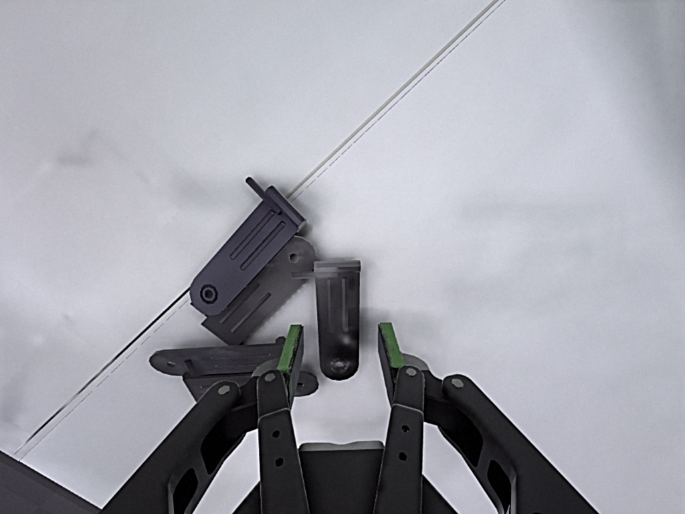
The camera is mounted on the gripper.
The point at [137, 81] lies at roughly 5.3 inches from the camera.
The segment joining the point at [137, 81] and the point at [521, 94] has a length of 8.8 inches.
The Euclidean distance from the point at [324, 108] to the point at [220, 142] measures 2.6 inches.
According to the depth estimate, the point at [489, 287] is 6.8 inches from the camera.
